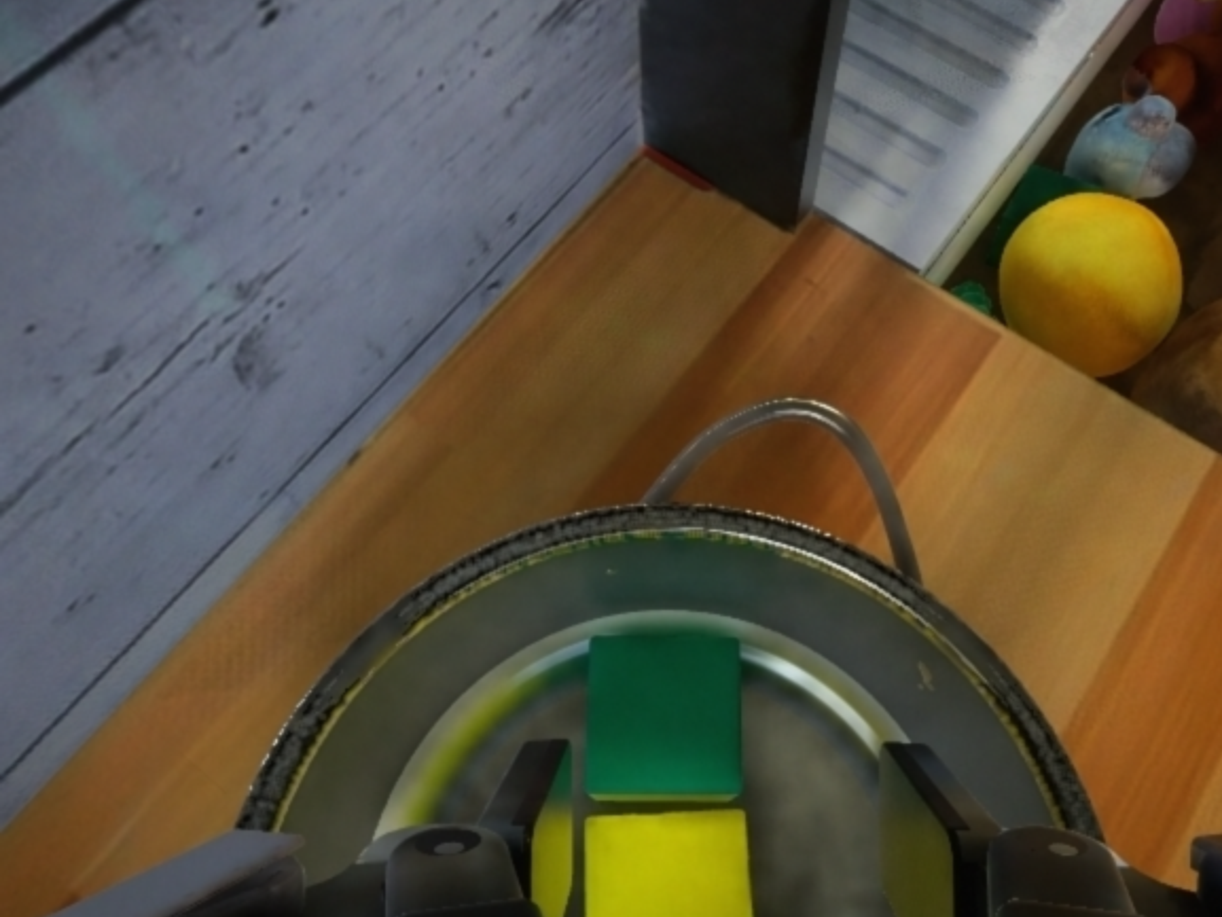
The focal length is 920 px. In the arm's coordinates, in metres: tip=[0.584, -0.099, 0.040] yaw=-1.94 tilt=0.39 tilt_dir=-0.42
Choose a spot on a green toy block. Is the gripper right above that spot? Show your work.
Green toy block: pixel (678, 744)
Going straight down, the gripper lands at: (712, 818)
Offset right in the image ~ -0.006 m
Offset up in the image ~ 0.014 m
Image right, in the arm's axes = (cos(yaw), sin(yaw)) = (cos(-1.94), sin(-1.94)) = (-0.361, -0.933)
Image up, in the arm's axes = (-sin(yaw), cos(yaw)) = (0.933, -0.361)
Move = offset right * image right + offset up * image up = -0.006 * (-0.361, -0.933) + 0.014 * (0.933, -0.361) = (0.015, 0.001) m
New position = tip + move = (0.584, -0.099) + (0.015, 0.001) = (0.599, -0.098) m
Length of the move = sqrt(0.015**2 + 0.001**2) = 0.015 m
Lined up (within 0.02 m)? 0.015 < 0.02, so yes
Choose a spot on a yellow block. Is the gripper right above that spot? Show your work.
Yellow block: pixel (685, 884)
Going straight down, the gripper lands at: (712, 818)
Offset right in the image ~ -0.005 m
Offset up in the image ~ -0.010 m
Image right, in the arm's axes = (cos(yaw), sin(yaw)) = (cos(-1.94), sin(-1.94)) = (-0.361, -0.933)
Image up, in the arm's axes = (-sin(yaw), cos(yaw)) = (0.933, -0.361)
Move = offset right * image right + offset up * image up = -0.005 * (-0.361, -0.933) + (-0.010) * (0.933, -0.361) = (-0.008, 0.008) m
New position = tip + move = (0.584, -0.099) + (-0.008, 0.008) = (0.576, -0.091) m
Length of the move = sqrt((-0.008)**2 + 0.008**2) = 0.011 m
Lined up (within 0.02 m)? 0.011 < 0.02, so yes
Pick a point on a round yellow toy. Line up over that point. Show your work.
Round yellow toy: pixel (1059, 278)
Going straight down, the gripper lands at: (712, 818)
Offset right in the image ~ 0.121 m
Offset up in the image ~ 0.168 m
Image right, in the arm's axes = (cos(yaw), sin(yaw)) = (cos(-1.94), sin(-1.94)) = (-0.361, -0.933)
Image up, in the arm's axes = (-sin(yaw), cos(yaw)) = (0.933, -0.361)
Move = offset right * image right + offset up * image up = 0.121 * (-0.361, -0.933) + 0.168 * (0.933, -0.361) = (0.113, -0.174) m
New position = tip + move = (0.584, -0.099) + (0.113, -0.174) = (0.697, -0.273) m
Length of the move = sqrt(0.113**2 + (-0.174)**2) = 0.207 m
Already lined up (within 0.02 m)? 0.207 >= 0.02, so no
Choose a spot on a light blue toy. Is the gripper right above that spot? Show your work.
Light blue toy: pixel (1151, 157)
Going straight down, the gripper lands at: (712, 818)
Offset right in the image ~ 0.171 m
Offset up in the image ~ 0.232 m
Image right, in the arm's axes = (cos(yaw), sin(yaw)) = (cos(-1.94), sin(-1.94)) = (-0.361, -0.933)
Image up, in the arm's axes = (-sin(yaw), cos(yaw)) = (0.933, -0.361)
Move = offset right * image right + offset up * image up = 0.171 * (-0.361, -0.933) + 0.232 * (0.933, -0.361) = (0.155, -0.243) m
New position = tip + move = (0.584, -0.099) + (0.155, -0.243) = (0.739, -0.342) m
Length of the move = sqrt(0.155**2 + (-0.243)**2) = 0.288 m
Lined up (within 0.02 m)? 0.288 >= 0.02, so no
